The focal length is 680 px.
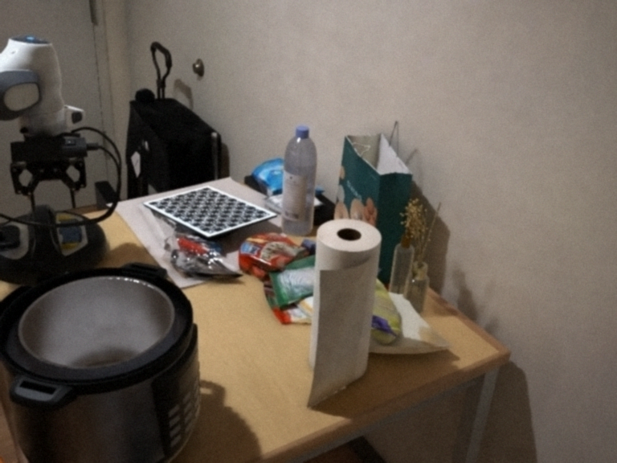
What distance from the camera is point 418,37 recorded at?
1405 mm

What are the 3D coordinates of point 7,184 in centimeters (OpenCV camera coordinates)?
(-132.7, -20.7, 298.2)

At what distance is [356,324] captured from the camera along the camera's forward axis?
45.29 inches

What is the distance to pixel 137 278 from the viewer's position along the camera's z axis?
1.09m

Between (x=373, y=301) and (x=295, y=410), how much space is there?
229 mm

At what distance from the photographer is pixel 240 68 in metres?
2.12

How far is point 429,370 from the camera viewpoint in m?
1.27

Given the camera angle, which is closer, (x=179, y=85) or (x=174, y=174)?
(x=174, y=174)

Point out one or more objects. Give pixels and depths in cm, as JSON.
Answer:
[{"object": "plastic bag", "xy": [186, 253], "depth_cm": 149.3}, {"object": "clear plastic bottle", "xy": [294, 162], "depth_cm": 156.2}, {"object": "small glass bottle", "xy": [418, 288], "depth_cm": 137.6}, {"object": "white paper towel roll", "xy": [357, 256], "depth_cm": 109.0}]

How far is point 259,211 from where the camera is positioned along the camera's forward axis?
5.462 feet

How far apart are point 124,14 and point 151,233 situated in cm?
166.2

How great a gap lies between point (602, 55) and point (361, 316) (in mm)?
569

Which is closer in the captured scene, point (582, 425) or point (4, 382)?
point (4, 382)

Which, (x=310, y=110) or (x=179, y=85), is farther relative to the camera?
(x=179, y=85)

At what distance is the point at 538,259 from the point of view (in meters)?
1.26

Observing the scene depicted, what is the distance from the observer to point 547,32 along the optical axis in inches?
44.71

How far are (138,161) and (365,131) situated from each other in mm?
1074

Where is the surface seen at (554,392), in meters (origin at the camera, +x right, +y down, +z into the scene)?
(0.474, 0.310, 1.302)
